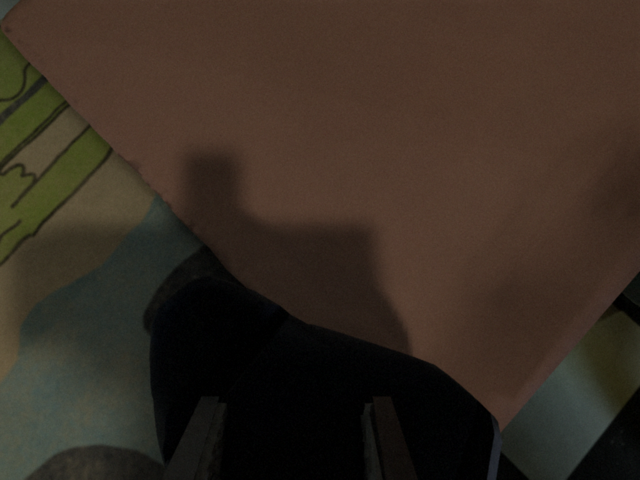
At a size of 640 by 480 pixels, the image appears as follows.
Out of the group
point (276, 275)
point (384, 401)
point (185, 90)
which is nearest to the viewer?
point (384, 401)

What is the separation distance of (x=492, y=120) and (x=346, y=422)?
21.8 centimetres

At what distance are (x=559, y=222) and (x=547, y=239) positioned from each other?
1.3 cm

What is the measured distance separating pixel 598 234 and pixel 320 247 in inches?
6.18

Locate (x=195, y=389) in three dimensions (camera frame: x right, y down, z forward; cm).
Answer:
(-3.2, 3.8, 11.5)

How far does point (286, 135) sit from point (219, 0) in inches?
3.91

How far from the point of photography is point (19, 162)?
257 mm

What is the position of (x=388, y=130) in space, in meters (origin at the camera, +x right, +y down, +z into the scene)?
(0.040, -0.064, 0.264)

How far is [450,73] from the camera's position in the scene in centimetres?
27.3

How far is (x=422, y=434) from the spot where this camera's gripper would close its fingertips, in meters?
0.032

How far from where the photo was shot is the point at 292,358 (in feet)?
0.374

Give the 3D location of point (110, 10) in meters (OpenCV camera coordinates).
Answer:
(-0.127, -0.139, 0.275)

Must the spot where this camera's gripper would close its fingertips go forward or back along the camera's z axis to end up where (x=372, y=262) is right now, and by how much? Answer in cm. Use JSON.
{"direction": "forward", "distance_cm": 13.6}

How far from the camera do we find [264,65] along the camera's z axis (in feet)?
0.887

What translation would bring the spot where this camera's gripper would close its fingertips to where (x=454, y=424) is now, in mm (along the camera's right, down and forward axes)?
(42, 3, 9)

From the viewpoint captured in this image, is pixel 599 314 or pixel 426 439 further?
pixel 599 314

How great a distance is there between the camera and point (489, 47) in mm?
278

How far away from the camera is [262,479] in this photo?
10.0 centimetres

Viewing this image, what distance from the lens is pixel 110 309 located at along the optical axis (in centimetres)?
24.1

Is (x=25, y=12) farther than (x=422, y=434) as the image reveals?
Yes

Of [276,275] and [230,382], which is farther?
[276,275]

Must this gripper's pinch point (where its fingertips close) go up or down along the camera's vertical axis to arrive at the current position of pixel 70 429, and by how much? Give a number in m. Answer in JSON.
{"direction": "down", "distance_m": 0.050}

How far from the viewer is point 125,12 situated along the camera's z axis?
275mm

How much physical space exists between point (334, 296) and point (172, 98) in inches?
5.83

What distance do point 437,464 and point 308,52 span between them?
0.236 metres

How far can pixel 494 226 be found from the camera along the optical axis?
9.98 inches

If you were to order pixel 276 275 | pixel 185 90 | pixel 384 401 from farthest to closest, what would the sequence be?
pixel 185 90 > pixel 276 275 > pixel 384 401
